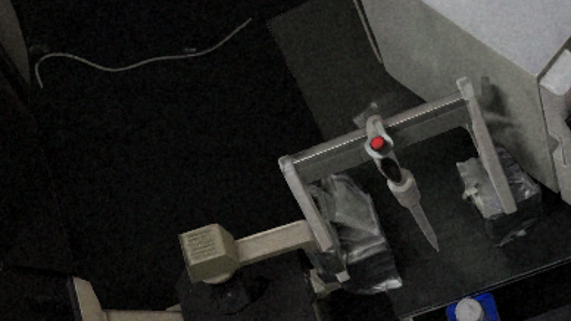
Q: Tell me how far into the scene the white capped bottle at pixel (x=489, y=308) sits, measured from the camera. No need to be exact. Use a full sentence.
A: The range from the camera to the white capped bottle at pixel (x=489, y=308) is 3.7m.
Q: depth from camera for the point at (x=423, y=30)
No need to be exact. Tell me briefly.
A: The point at (x=423, y=30) lies at roughly 3.5m from the camera.
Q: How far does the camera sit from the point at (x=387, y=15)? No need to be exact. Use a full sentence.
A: From the viewpoint of this photo, the point at (x=387, y=15) is 3.6m away.
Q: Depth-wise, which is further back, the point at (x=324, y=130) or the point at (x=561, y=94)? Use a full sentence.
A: Measured from the camera, the farther of the point at (x=324, y=130) and the point at (x=561, y=94) is the point at (x=324, y=130).
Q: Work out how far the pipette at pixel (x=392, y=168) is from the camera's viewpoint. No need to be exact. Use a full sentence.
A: The range from the camera to the pipette at pixel (x=392, y=168) is 3.4m.
